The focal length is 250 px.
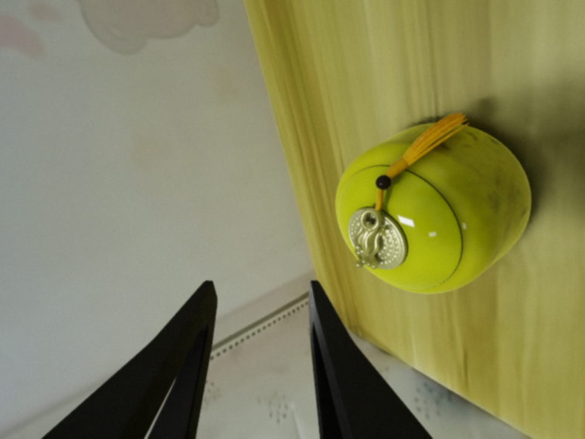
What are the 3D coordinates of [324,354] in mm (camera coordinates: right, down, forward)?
(9, 38, 73)

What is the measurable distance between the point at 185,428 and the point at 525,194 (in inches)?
8.84

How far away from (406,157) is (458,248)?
2.50 inches

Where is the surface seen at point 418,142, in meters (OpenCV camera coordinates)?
(0.077, -0.047, 0.159)

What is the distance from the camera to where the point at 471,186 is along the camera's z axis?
153mm

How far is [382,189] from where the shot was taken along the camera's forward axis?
0.537 ft

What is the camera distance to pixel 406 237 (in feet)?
0.555

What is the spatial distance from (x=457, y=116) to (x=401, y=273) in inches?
4.33

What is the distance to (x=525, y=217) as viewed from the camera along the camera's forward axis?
0.178 meters

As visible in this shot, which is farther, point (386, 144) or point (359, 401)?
point (386, 144)

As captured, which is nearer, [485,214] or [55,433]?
[55,433]

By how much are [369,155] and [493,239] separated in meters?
0.094

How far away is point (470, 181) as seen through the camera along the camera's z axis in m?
0.154

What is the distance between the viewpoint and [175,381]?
0.280 ft

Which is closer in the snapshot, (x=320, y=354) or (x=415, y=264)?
(x=320, y=354)

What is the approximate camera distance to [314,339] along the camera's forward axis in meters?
0.094

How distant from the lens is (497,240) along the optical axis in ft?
0.526
